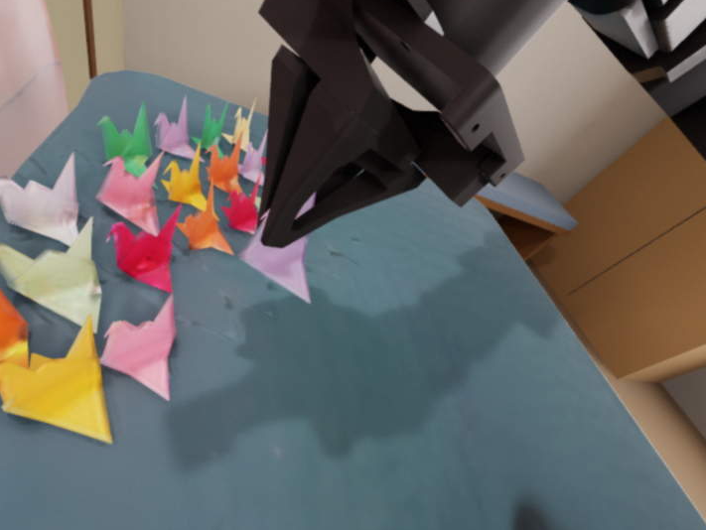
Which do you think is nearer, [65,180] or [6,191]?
[6,191]

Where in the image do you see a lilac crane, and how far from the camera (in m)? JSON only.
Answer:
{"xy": [288, 269], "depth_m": 0.167}

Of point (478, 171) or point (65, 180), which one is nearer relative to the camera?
point (478, 171)

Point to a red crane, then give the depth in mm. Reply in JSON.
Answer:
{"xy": [144, 254], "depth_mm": 198}

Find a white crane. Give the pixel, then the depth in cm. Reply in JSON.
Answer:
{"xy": [37, 208], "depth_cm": 18.7}

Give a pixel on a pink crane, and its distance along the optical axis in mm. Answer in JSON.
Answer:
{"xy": [121, 197], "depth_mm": 224}

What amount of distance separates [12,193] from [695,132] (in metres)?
0.537

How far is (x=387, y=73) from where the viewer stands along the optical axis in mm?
1609

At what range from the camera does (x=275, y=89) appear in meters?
0.120

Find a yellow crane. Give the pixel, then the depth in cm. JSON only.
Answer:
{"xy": [70, 382], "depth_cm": 14.1}

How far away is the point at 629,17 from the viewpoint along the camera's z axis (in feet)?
0.493

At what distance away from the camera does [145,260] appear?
20.0 cm

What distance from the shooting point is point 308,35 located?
0.111 metres

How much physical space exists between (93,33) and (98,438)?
134.2cm

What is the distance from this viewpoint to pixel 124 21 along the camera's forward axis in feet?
4.107

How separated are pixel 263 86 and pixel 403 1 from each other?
1691 mm

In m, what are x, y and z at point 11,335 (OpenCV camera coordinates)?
(-0.168, 0.036, 0.141)

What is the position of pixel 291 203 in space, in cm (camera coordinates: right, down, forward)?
(-2.7, -2.4, 13.3)

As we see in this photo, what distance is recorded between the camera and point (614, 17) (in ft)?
0.526

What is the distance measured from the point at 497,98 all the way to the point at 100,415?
0.670 ft

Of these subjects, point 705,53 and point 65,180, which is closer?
point 65,180

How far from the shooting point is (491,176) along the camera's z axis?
121mm
